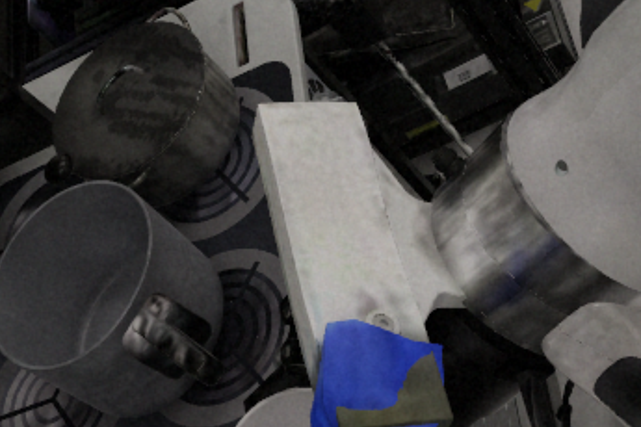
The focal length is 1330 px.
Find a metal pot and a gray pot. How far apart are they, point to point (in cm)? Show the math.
Metal pot: pixel (209, 112), depth ≈ 84.5 cm
Gray pot: pixel (140, 333), depth ≈ 72.2 cm
Gap across the image ≈ 13.4 cm
Depth gap = 84.5 - 72.2 = 12.3 cm
Total distance = sqrt(gap across the image^2 + depth gap^2) = sqrt(13.4^2 + 12.3^2) = 18.2 cm
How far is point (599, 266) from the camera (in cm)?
44.1
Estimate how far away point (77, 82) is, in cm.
89.4
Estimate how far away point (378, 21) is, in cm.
110.5
